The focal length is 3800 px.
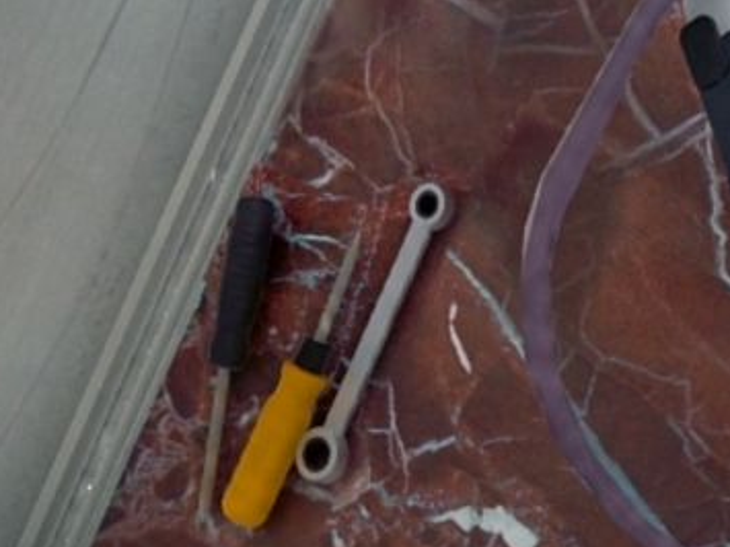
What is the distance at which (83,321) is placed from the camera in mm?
1789

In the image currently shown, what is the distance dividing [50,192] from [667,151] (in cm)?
31.3

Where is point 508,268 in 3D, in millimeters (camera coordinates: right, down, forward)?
(61, -2, 1615)

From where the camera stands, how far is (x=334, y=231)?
1.67 metres

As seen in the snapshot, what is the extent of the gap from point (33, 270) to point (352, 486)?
0.20 metres

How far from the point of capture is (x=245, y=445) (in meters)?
1.69

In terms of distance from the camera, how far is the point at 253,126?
172.6 centimetres

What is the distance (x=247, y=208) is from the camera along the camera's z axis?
1.68m

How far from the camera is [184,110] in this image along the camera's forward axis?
1.78 m

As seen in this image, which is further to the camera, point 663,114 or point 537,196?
point 663,114

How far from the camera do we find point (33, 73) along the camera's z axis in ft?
5.56

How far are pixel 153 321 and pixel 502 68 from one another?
22.7 centimetres

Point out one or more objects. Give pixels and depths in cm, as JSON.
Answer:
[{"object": "yellow handled screwdriver", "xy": [284, 404], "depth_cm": 165.2}, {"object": "silver wrench", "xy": [330, 436], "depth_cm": 164.7}, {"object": "black handled screwdriver", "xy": [237, 284], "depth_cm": 167.9}]

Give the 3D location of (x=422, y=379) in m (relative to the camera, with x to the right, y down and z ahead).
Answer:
(0.025, 0.046, 1.634)

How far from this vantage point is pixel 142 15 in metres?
1.73

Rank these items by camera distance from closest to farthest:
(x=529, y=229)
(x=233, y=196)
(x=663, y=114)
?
(x=529, y=229) → (x=663, y=114) → (x=233, y=196)

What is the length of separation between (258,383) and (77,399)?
0.497 ft

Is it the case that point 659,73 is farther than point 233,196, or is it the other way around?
point 233,196
